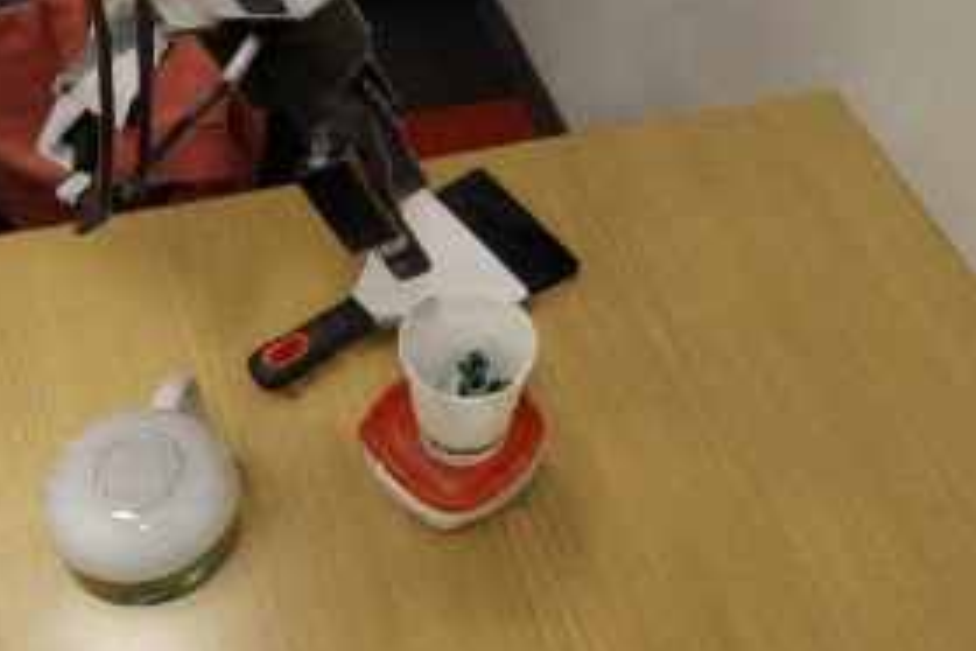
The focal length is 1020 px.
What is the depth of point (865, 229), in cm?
106.1
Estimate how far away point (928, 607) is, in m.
0.821
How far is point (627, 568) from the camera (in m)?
0.785
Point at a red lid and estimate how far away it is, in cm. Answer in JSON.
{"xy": [526, 432], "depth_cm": 74.6}
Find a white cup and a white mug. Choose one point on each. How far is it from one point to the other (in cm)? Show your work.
White cup: pixel (428, 344), depth ≈ 69.9 cm
White mug: pixel (113, 491), depth ≈ 64.7 cm
Offset in the image plane ≈ 20.9 cm
Depth offset = 69.9 - 64.7 = 5.2 cm
Straight-line distance = sqrt(offset in the image plane^2 + depth offset^2) = sqrt(20.9^2 + 5.2^2) = 21.5 cm
